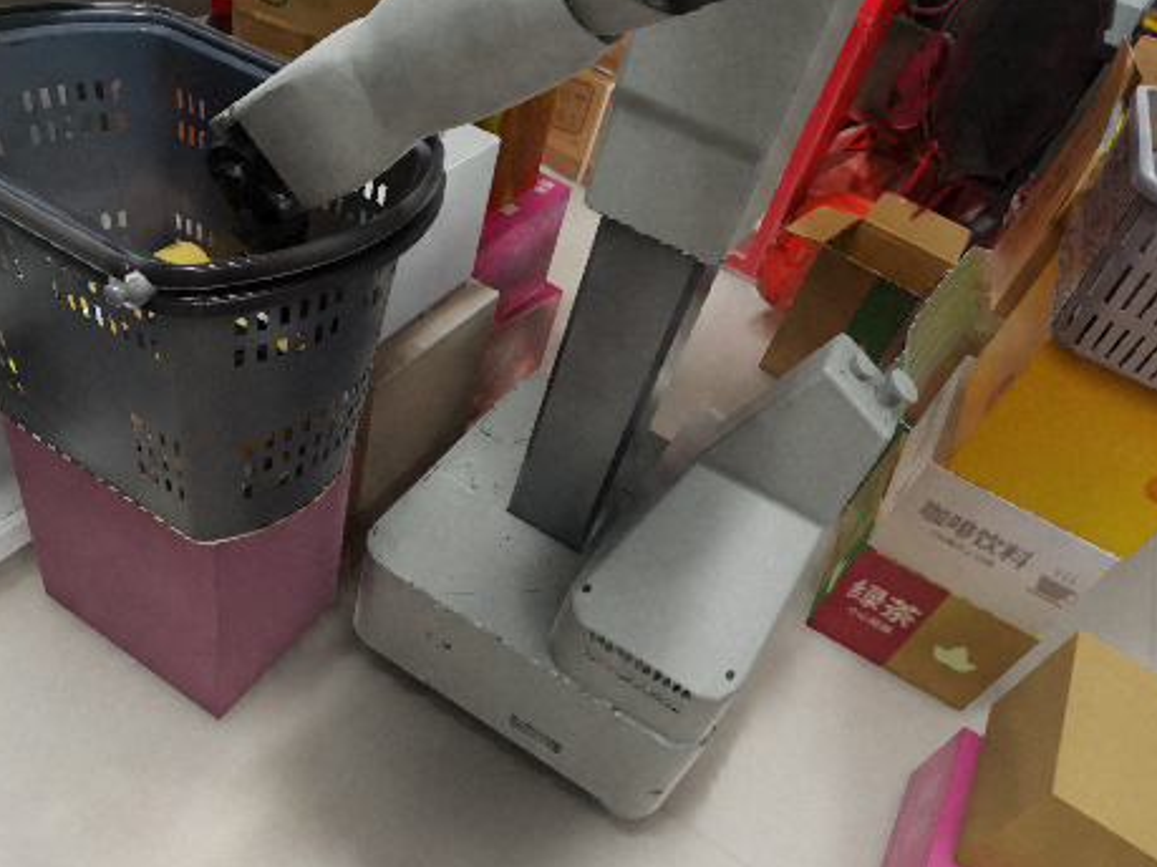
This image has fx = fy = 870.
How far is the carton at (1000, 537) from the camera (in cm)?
137.7
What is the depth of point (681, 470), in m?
1.044
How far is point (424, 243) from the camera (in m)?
1.135
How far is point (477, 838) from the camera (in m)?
1.136
